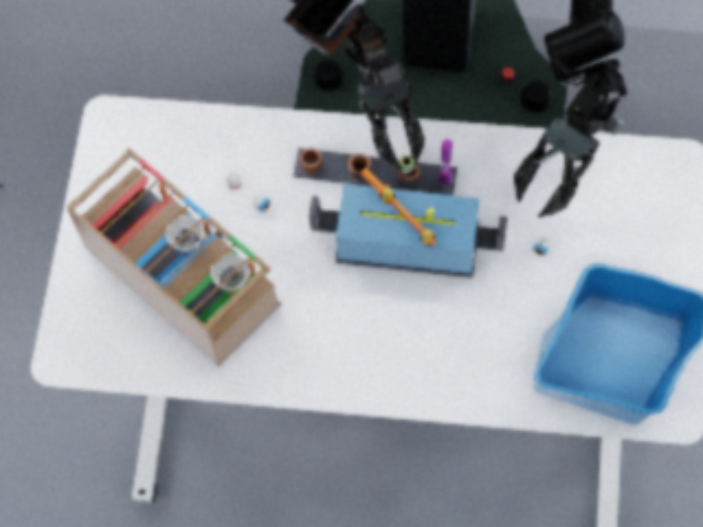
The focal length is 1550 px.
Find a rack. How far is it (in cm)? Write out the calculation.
Position in the image: (126, 242)
Edge pixels: (92, 182), (256, 327)
Size in pixels = √((256 - 92)² + (327 - 182)²) = 219 px
Actual size ≈ 38.6 cm
Distance = focal length × actual size / size in pixels = 1550 × 38.6 / 219 = 273.2 cm
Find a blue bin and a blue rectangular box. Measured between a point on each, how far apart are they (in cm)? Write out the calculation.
Blue bin: pixel (625, 317), depth ≈ 276.2 cm
Blue rectangular box: pixel (396, 249), depth ≈ 274.9 cm
Gap across the image ≈ 42.4 cm
Depth gap = 276.2 - 274.9 = 1.3 cm
Total distance = √(gap across the image² + depth gap²) = √(42.4² + 1.3²) = 42.4 cm
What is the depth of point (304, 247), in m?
2.851
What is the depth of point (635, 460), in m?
3.472
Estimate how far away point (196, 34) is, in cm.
397.3
